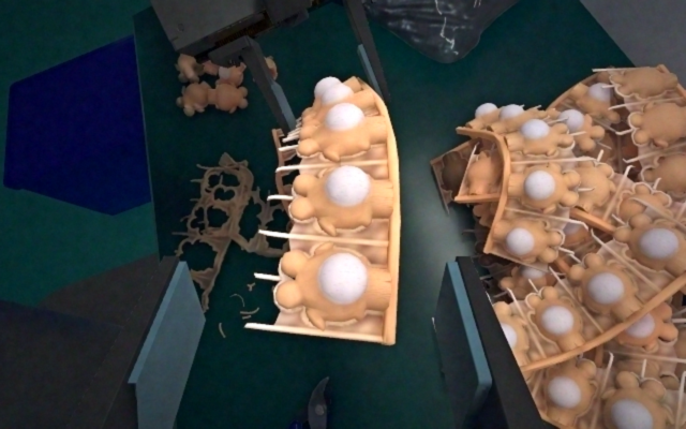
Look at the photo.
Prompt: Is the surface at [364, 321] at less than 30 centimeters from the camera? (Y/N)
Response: Y

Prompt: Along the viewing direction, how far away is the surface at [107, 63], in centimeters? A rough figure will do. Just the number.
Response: 110

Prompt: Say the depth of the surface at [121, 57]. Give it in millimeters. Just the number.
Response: 1098

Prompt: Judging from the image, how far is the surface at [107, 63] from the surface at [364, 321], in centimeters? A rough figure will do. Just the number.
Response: 121

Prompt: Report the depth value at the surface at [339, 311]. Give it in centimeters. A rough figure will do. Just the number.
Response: 16

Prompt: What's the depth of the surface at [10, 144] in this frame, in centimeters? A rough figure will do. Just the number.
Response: 105

